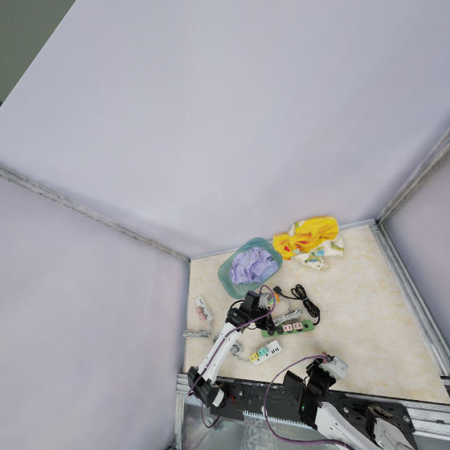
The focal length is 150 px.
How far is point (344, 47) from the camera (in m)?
0.288
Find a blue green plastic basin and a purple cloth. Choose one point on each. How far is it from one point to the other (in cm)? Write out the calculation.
Blue green plastic basin: pixel (243, 288), depth ~ 95.1 cm
Purple cloth: pixel (259, 270), depth ~ 89.5 cm
Gap in the image plane ~ 15.2 cm
Depth gap = 95.1 - 89.5 = 5.6 cm
Straight-line distance = sqrt(gap in the image plane**2 + depth gap**2) = sqrt(15.2**2 + 5.6**2) = 16.2 cm
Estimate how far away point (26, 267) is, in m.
0.483
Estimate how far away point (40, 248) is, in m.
0.520
